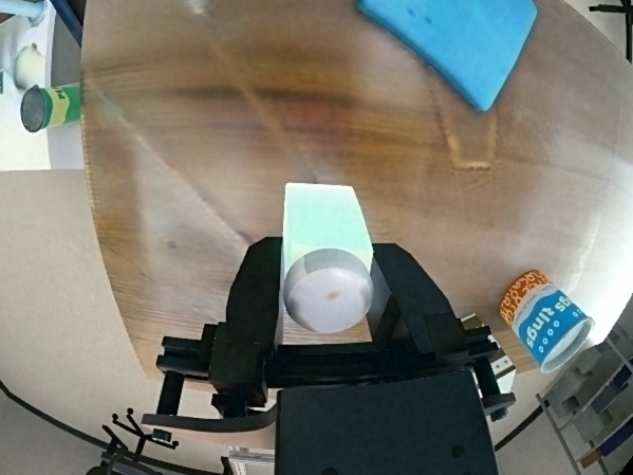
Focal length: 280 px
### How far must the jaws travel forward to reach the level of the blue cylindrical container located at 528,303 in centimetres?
2.9 centimetres ahead.

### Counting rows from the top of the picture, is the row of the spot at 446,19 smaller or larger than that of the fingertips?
The row number is smaller for the spot at 446,19.

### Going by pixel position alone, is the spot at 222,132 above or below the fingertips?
The spot at 222,132 appears above the fingertips in the photo.

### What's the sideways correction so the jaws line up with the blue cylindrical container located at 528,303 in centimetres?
20.0 centimetres right or so.

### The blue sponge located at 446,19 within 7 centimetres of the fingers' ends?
No.

